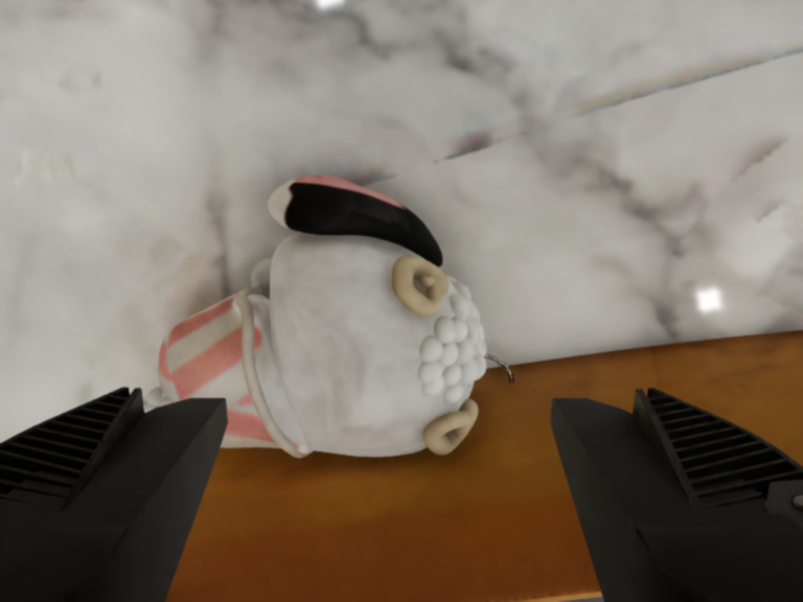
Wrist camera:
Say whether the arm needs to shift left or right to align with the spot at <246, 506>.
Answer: left
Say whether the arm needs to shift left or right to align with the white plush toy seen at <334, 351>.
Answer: left
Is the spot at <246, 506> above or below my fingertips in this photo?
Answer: below
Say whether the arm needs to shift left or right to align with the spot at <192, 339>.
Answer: left
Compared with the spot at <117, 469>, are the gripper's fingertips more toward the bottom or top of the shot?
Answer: top
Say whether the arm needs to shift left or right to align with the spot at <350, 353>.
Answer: left
